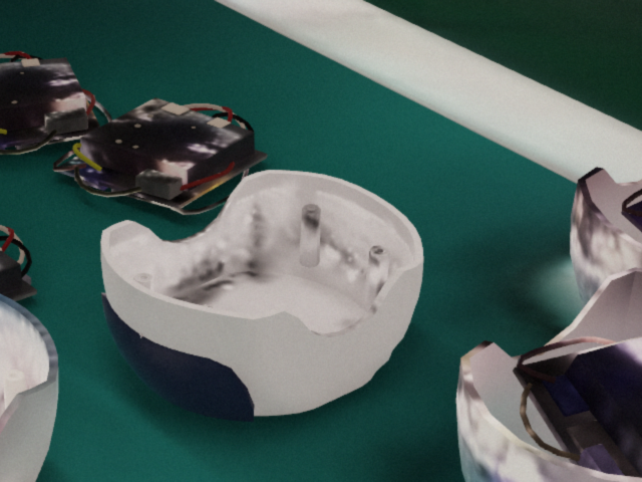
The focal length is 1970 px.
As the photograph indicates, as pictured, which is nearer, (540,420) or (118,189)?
(540,420)

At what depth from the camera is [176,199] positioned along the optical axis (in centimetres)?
62.8

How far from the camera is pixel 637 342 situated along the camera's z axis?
0.49 meters

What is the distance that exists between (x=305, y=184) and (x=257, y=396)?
0.276 ft

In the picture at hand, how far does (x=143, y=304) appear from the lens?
0.52 meters

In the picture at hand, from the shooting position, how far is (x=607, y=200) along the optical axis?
58.5 cm

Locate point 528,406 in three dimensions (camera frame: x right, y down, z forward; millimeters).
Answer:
(55, 44, 528)

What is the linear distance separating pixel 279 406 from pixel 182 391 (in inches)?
1.04

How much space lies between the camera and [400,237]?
0.57m

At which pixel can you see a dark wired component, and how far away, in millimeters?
(48, 109), 670 millimeters

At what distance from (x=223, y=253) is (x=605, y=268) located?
115mm

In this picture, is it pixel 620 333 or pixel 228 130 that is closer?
pixel 620 333

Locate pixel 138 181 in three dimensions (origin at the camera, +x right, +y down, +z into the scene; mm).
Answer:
(-58, -19, 632)

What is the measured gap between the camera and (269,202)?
23.20 inches

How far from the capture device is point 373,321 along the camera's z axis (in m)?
0.54

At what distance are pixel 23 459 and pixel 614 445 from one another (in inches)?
5.68

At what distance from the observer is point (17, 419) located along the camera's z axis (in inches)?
18.71

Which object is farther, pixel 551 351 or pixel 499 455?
pixel 551 351
